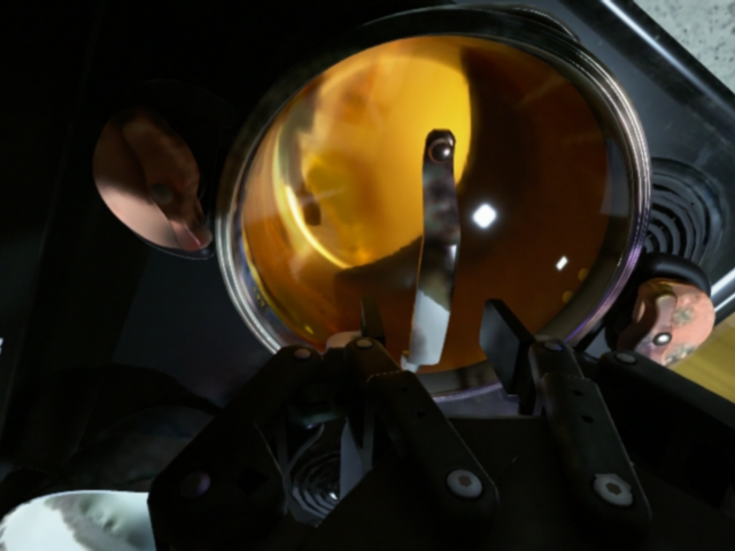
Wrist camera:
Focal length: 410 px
Question: which one closer to camera, the surface at column 433, row 215 or the surface at column 492, row 468? Tell me briefly.
Answer: Pretty sure it's the surface at column 492, row 468.

Question: Which one is closer to the lens, the surface at column 488, row 550 or the surface at column 326, row 67, in this image? Tell me briefly.
Answer: The surface at column 488, row 550 is closer.

Question: Estimate how far from the lens the surface at column 528, row 386 is. Tell me briefly.
Answer: 129 mm from the camera.

Question: Estimate the distance between the camera and the surface at column 683, row 406. Tell me briefly.
Answer: The depth is 102 mm.

Question: Tell me the distance from the viewpoint to the surface at column 77, row 303. Tell me briefly.
Answer: About 392 mm.

Question: How far does the surface at column 433, row 215 sit from the surface at column 77, row 303? Tell me briefly.
Answer: Close to 391 mm.

Question: What is the distance between the surface at column 683, row 406 and the surface at column 528, row 386, measured point to point? Tell me briefly.
Answer: ~38 mm

